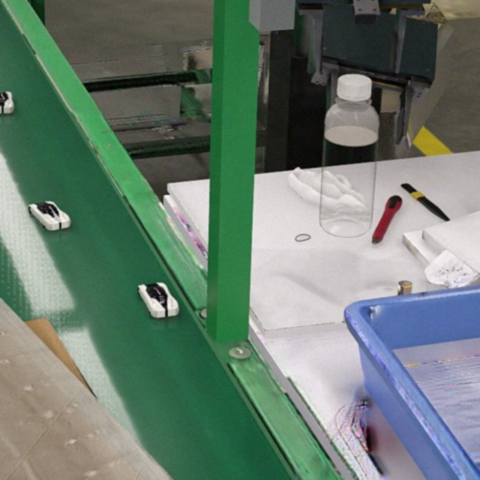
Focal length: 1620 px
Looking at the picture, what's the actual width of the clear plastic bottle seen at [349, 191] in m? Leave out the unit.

0.06

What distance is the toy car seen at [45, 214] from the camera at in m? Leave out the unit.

1.97

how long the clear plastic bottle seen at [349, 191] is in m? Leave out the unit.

0.16

